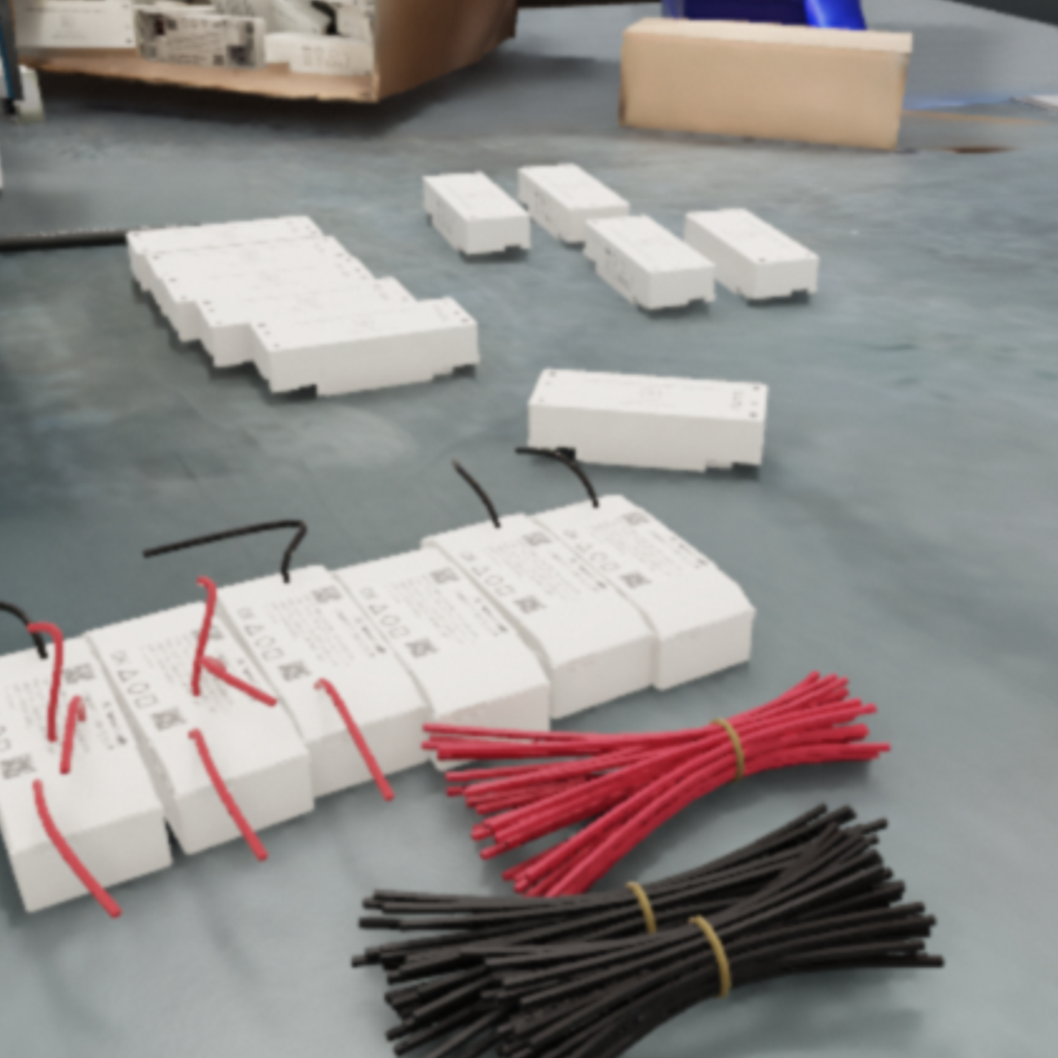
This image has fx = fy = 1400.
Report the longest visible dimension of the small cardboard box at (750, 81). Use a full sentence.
End to end, the small cardboard box at (750, 81) spans about 8.5 in.
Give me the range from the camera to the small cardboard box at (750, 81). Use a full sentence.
The small cardboard box at (750, 81) sits 41.3 in from the camera.
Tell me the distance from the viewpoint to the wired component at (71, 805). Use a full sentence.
Looking through the camera, the wired component at (71, 805) is about 13.5 in away.
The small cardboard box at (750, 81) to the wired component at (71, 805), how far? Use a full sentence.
The actual distance between the small cardboard box at (750, 81) and the wired component at (71, 805) is close to 33.5 in.
